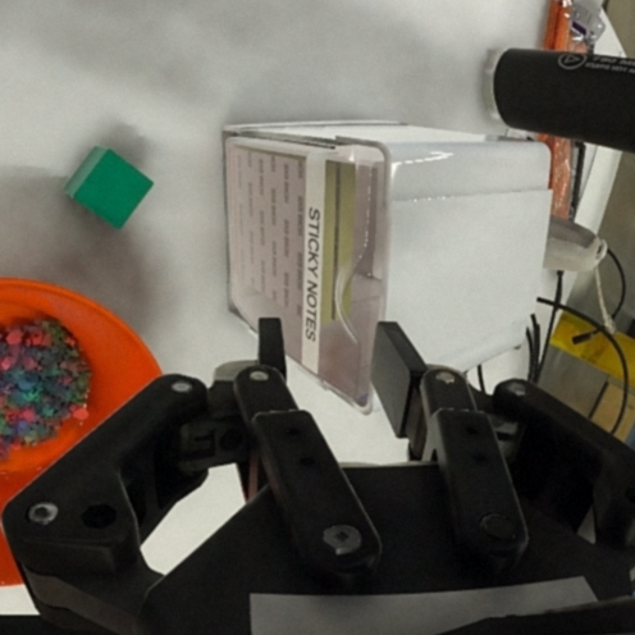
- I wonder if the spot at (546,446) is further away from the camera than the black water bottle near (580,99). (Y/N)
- N
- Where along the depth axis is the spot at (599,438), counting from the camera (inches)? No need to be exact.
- 4 inches
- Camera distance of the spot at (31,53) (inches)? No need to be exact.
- 8 inches
